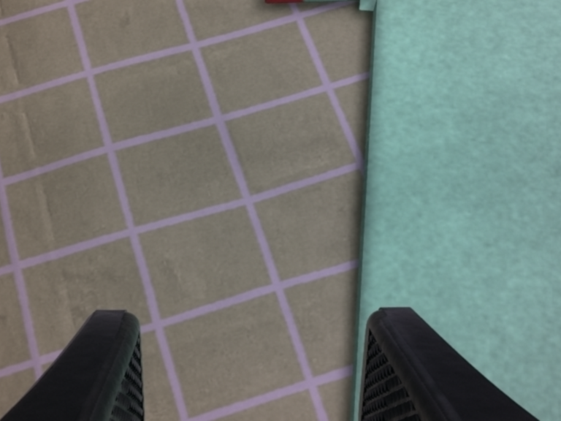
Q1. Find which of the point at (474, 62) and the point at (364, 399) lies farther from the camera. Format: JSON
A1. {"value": "point at (474, 62)"}

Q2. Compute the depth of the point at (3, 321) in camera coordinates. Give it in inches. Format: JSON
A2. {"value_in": 11.8}

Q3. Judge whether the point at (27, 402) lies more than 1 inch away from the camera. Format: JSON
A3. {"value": true}

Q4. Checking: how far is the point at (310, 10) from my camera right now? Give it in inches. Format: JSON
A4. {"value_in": 14.0}

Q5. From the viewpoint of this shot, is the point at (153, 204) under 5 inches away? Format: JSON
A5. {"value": false}

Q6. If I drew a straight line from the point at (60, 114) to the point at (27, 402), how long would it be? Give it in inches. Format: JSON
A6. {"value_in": 10.6}

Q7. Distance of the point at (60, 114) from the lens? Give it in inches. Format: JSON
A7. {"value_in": 13.1}

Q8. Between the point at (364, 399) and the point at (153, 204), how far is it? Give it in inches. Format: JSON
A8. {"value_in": 8.6}

